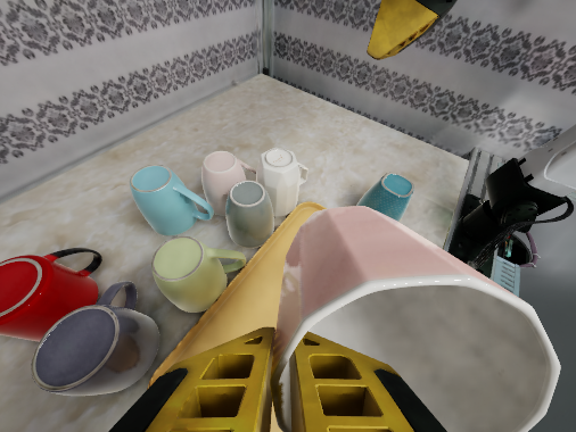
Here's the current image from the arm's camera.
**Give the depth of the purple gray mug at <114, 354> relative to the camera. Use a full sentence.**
From where the picture was taken, the purple gray mug at <114, 354> is about 219 millimeters away.

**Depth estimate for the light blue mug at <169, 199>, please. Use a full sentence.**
The depth of the light blue mug at <169, 199> is 329 millimeters.

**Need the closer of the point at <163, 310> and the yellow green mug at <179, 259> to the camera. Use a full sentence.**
Of the yellow green mug at <179, 259> and the point at <163, 310>, the one nearer the lens is the yellow green mug at <179, 259>.

